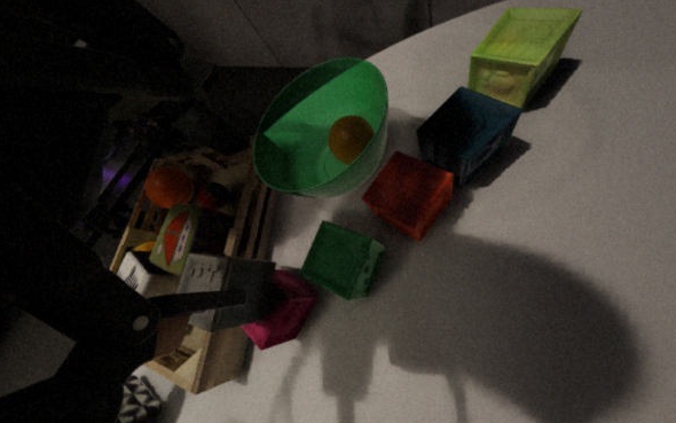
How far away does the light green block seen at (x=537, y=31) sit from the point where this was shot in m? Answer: 0.18 meters
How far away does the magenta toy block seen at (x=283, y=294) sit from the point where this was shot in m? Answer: 0.20 meters
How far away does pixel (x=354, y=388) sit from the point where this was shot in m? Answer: 0.20 meters
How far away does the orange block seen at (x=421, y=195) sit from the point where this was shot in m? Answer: 0.18 meters
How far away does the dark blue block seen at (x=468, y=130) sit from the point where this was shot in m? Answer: 0.18 meters
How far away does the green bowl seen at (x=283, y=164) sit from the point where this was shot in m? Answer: 0.27 meters
